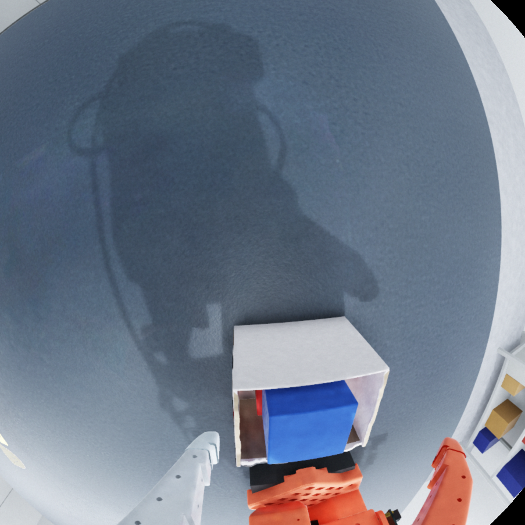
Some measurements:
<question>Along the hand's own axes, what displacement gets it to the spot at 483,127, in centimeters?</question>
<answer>17.5 cm to the right; 16.0 cm up; 4.6 cm forward</answer>
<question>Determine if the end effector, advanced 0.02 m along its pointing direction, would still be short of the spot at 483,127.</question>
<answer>Yes</answer>
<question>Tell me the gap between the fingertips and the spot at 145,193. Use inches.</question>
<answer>Approximately 4.6 in</answer>
